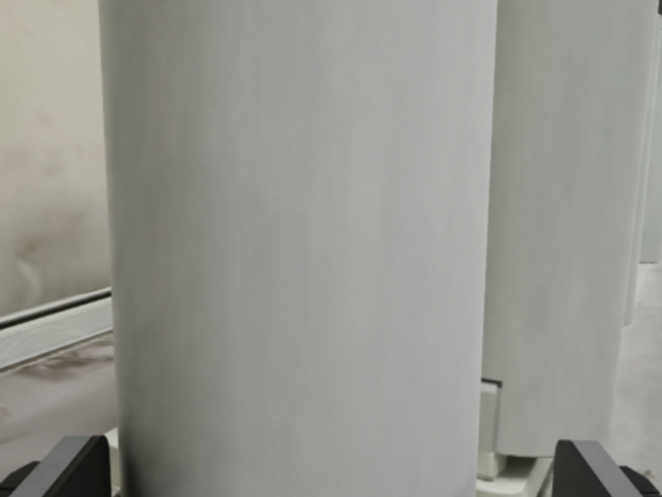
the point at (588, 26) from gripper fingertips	162 mm
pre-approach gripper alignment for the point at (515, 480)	right: 62 mm, down: 54 mm
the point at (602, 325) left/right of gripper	right
